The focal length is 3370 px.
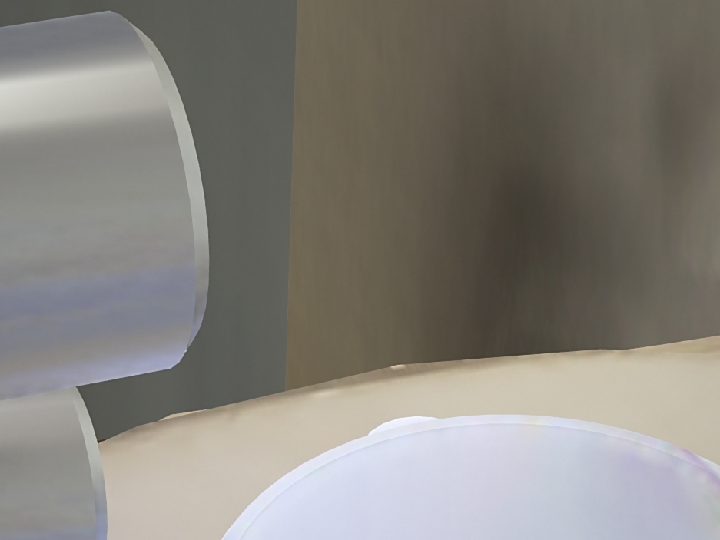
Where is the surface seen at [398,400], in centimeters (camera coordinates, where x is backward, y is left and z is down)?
(-61.3, -0.7, 2.4)

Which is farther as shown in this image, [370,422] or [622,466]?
[370,422]

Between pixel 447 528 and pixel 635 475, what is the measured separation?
2.7 cm

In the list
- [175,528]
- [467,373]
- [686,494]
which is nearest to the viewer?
[686,494]

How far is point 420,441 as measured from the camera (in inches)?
17.57

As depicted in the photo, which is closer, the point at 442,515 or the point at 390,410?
the point at 442,515

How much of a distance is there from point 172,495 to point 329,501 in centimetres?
14.7

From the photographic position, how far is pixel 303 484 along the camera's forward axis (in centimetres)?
43.8

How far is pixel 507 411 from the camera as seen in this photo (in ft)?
2.006

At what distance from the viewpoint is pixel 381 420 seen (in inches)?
23.92

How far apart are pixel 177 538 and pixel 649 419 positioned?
3.64 inches

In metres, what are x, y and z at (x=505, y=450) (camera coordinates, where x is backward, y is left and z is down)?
(-0.449, -0.019, 0.024)

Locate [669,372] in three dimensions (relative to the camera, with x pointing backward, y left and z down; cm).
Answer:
(-62.4, -5.7, 1.9)

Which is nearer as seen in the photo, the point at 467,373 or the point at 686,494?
the point at 686,494

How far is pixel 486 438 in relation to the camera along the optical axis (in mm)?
448

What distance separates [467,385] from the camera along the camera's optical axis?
2.026 ft

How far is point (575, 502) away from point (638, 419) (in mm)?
159

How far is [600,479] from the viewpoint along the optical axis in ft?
1.475

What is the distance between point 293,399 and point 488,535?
0.518 ft

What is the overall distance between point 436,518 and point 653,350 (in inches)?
7.32

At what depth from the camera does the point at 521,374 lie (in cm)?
62.1

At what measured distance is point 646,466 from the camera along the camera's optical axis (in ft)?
1.460

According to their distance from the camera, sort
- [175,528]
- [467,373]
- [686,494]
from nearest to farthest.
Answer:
[686,494], [175,528], [467,373]
